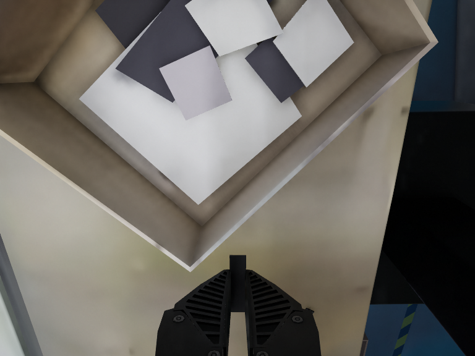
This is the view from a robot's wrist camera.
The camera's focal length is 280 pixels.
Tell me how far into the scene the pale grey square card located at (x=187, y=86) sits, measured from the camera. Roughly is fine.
20 centimeters
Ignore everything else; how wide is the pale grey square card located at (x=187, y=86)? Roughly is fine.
4 centimeters
